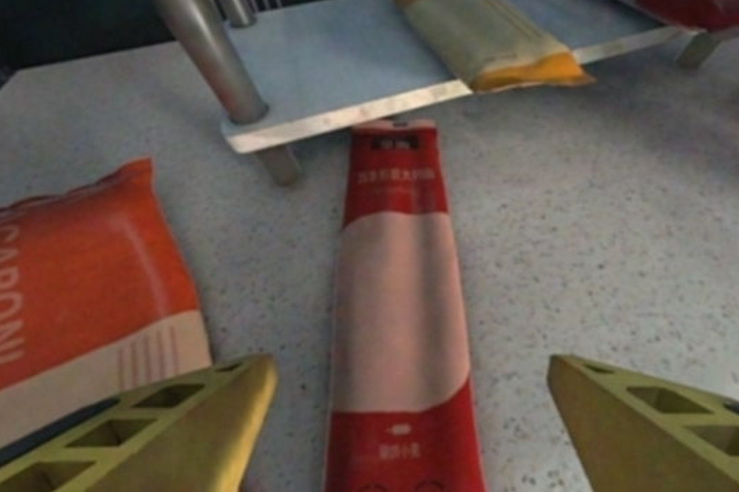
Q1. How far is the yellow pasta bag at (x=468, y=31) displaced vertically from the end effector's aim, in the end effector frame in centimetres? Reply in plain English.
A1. It's 15.5 centimeters up.

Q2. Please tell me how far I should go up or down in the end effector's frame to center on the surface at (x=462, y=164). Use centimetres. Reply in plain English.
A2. Roughly 5.9 centimeters up.

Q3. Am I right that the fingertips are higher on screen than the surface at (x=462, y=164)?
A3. No.

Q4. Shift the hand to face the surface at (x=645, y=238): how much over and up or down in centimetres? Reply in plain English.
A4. The move is 17.2 centimeters right and 1.1 centimeters up.

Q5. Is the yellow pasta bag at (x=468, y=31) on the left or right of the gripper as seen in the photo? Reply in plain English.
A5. For the yellow pasta bag at (x=468, y=31), it's right.

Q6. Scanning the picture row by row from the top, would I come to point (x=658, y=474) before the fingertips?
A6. No.

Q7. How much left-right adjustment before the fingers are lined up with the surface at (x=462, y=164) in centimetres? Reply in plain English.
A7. For the surface at (x=462, y=164): 5.1 centimeters right.

